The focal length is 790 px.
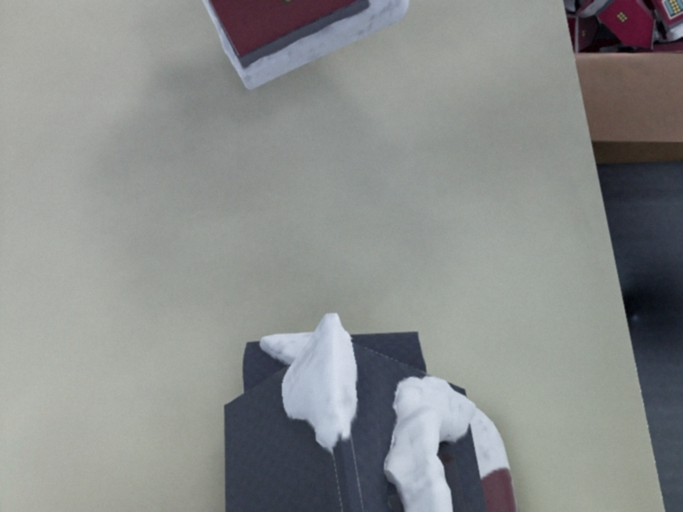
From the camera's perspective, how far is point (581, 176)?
31.3 centimetres

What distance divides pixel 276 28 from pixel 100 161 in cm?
10.8

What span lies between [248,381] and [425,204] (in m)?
0.14

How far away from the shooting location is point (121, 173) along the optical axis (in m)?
0.34

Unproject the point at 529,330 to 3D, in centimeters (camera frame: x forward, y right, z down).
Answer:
(27.6, 6.6, 2.6)

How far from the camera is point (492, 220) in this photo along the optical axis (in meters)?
0.30

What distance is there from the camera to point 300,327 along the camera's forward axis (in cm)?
28.5

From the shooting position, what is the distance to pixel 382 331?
0.28 metres

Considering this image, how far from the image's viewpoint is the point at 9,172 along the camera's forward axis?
0.34 metres

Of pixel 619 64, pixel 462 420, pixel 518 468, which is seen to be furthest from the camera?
pixel 619 64

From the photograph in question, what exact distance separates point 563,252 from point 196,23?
212 millimetres

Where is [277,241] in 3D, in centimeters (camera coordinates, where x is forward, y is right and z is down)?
(30.7, -2.5, -0.6)

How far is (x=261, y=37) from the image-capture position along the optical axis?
0.28 meters

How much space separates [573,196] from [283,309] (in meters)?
0.12

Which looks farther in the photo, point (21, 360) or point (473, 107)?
point (473, 107)

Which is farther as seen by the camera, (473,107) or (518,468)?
(473,107)

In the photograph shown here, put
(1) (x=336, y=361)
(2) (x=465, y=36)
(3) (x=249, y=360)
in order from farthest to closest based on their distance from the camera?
1. (2) (x=465, y=36)
2. (3) (x=249, y=360)
3. (1) (x=336, y=361)

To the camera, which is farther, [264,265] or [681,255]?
[681,255]

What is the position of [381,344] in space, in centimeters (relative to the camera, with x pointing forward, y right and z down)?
(20.2, 1.0, 2.3)

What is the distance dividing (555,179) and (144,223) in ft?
0.54

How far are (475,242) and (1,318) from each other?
182 millimetres

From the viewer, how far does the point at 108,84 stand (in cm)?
36.7

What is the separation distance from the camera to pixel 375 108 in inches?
13.53
